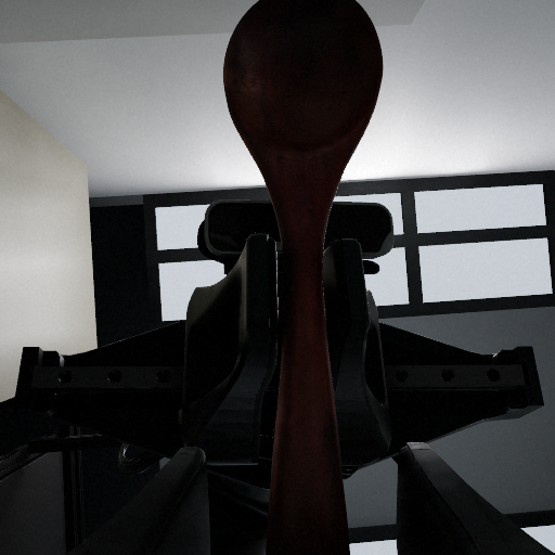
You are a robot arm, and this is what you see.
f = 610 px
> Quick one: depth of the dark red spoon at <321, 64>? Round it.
16 centimeters
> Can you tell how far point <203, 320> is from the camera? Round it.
18 centimeters
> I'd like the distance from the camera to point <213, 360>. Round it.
18 centimeters
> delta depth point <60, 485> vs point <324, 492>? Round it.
154 centimeters
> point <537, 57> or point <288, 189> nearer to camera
point <288, 189>
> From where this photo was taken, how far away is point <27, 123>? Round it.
158 centimeters
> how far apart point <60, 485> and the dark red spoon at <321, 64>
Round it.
172 centimeters
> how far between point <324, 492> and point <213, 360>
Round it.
8 centimeters
